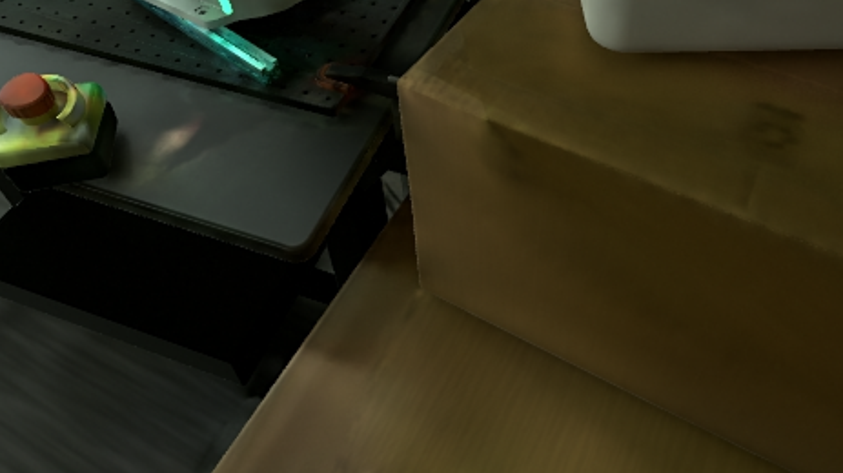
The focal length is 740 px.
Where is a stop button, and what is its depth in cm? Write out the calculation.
Position in the image: (48, 117)
Edge pixels: (52, 75), (52, 187)
Apparent size = 187 - 75 = 112 px
True size ≈ 10.0 cm
Depth = focal length · true size / apparent size = 740 · 10.0 / 112 = 66.1 cm
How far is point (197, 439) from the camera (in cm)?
129.0
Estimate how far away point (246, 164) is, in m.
0.682
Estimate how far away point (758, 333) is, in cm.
46.6
